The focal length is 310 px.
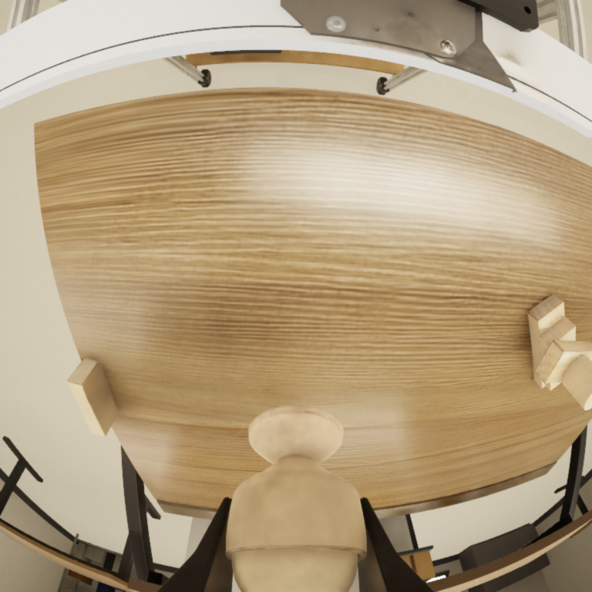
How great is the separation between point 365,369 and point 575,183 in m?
0.21

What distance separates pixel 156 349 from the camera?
19.4 cm

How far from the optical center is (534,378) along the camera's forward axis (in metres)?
0.22

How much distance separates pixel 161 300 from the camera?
0.18m

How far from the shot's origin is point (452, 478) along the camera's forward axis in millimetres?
294

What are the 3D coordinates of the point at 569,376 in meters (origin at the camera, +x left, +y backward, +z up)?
(-0.201, -0.155, -0.059)

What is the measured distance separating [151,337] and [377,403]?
173 millimetres

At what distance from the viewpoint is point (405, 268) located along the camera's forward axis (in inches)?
6.72

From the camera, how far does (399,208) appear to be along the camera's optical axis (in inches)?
6.09

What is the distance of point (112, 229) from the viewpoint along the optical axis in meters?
0.15

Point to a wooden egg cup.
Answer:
(257, 509)

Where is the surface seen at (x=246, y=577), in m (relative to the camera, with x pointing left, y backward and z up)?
(0.014, -0.061, -0.081)

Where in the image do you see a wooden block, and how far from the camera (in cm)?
(85,388), 17.8 cm

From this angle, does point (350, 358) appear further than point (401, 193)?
Yes

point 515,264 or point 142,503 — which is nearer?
point 515,264

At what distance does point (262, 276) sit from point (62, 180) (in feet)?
0.46

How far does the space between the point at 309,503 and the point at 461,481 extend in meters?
0.36

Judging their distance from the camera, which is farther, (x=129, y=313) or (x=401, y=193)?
(x=129, y=313)

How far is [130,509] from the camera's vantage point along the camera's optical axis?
0.848ft
